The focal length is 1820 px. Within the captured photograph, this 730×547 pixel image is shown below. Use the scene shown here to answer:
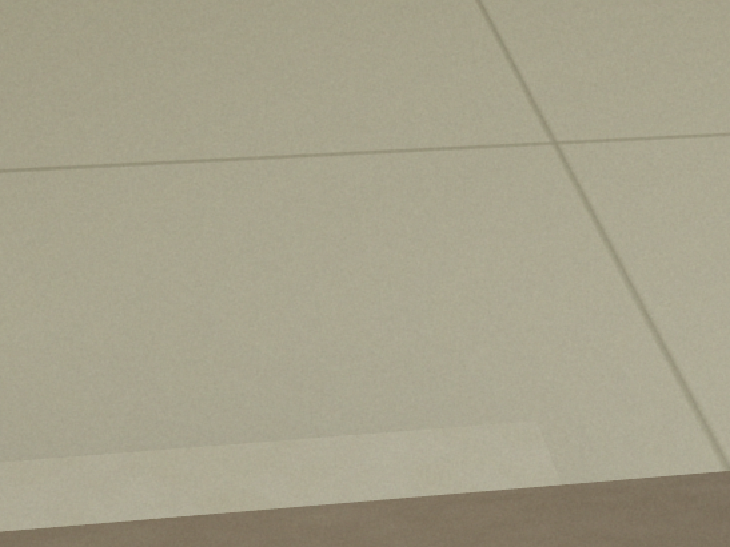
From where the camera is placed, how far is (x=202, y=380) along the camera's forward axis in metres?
1.092

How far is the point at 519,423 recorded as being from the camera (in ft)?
3.471

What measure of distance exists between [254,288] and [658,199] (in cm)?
31.2

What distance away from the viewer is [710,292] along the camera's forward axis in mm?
1191

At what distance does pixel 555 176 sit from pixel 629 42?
26.4 centimetres

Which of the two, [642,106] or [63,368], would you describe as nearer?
[63,368]

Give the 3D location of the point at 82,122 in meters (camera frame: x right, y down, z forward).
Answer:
(-0.214, -0.115, 1.390)

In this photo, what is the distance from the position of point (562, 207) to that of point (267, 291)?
236 millimetres

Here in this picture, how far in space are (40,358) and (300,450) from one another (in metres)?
0.185

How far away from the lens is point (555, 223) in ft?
4.158

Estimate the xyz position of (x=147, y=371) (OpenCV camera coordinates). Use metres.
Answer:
(-0.131, 0.059, 1.100)

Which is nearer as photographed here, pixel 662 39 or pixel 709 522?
pixel 709 522

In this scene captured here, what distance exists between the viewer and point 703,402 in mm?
1082

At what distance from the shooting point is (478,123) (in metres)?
1.402

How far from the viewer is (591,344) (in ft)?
3.720

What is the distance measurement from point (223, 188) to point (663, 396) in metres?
0.378

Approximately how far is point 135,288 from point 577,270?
0.956 ft

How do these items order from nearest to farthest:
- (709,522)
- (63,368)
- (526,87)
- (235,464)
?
(709,522) → (235,464) → (63,368) → (526,87)

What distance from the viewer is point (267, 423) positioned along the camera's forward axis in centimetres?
105.6

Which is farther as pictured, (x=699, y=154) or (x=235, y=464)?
(x=699, y=154)

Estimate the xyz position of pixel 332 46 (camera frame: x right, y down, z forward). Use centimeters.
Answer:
(-2.7, -19.0, 152.3)

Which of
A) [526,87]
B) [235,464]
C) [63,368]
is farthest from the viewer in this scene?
[526,87]

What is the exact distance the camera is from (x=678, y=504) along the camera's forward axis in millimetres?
754
